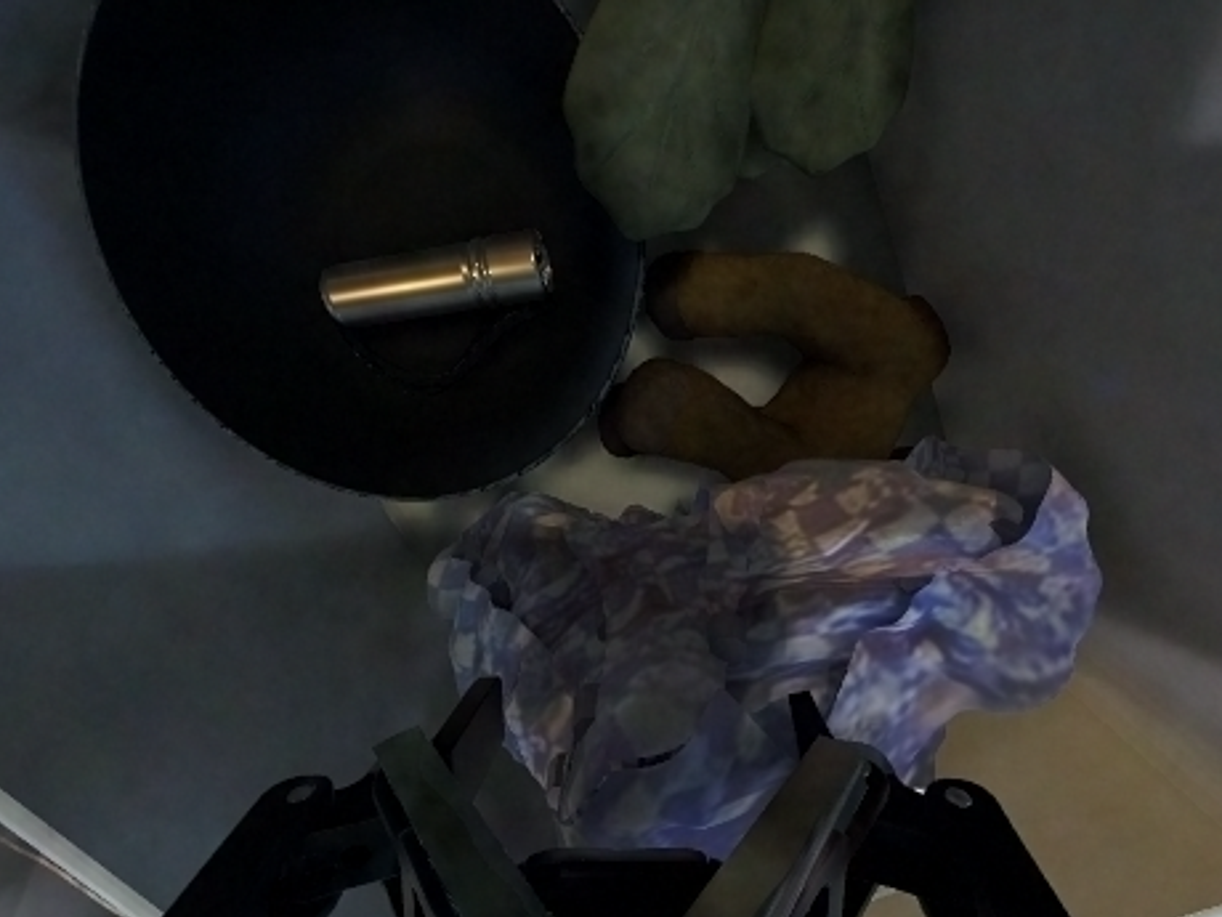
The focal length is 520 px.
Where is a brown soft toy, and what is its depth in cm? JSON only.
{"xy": [864, 330], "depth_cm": 18.8}
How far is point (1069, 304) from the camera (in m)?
0.15
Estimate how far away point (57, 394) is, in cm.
15.2
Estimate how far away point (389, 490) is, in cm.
19.8
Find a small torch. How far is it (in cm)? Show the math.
Location: (381, 285)
Opposite edges: (343, 338), (552, 298)
Apparent size = √((552 − 343)² + (338 − 298)²) = 213 px
Actual size ≈ 9.1 cm
Depth = focal length × actual size ÷ apparent size = 520 × 9.1 ÷ 213 = 22.2 cm
